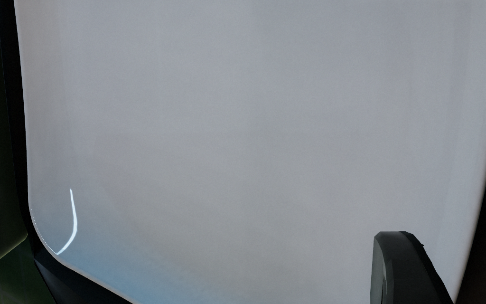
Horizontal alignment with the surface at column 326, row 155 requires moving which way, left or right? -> left
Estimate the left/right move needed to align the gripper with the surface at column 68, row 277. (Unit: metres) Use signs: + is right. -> -0.14
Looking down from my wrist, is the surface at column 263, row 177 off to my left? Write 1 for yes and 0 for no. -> 1
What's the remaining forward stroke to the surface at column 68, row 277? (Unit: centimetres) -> 17
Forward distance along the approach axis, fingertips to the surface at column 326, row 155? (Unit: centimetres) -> 9
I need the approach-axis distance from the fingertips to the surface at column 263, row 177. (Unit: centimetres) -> 11
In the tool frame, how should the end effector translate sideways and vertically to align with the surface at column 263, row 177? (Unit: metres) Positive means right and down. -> [-0.03, 0.03]
